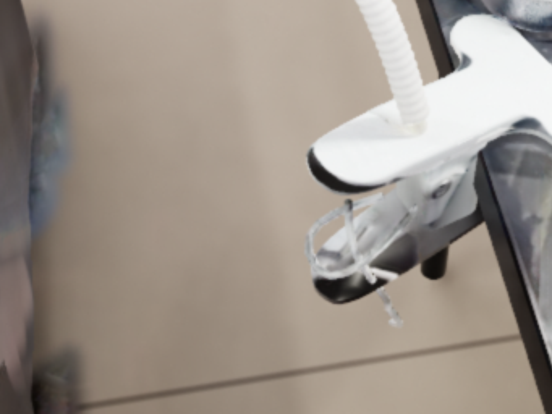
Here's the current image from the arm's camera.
The distance from the camera to the gel jar at pixel <502, 2> is 16.1 inches.
Of the spot at pixel <322, 288> and the spot at pixel <513, 298>, the one in front from the camera's view is the spot at pixel <513, 298>.
The camera is separated from the spot at pixel <470, 168> by 15.2 inches.
The segment joining the spot at pixel <470, 168> and the gel jar at pixel <502, 2> has a length of 2.7 inches.
The camera sees the spot at pixel <444, 178> at a depth of 15.1 inches.
Of the spot at pixel <423, 146> and the spot at pixel <36, 60>, the more distant from the viewpoint is the spot at pixel <36, 60>.
The distance between the lens and the spot at pixel <526, 333> is 13.7 inches.
The spot at pixel <423, 146> lies at a distance from the spot at pixel <513, 298> of about 2.4 inches.
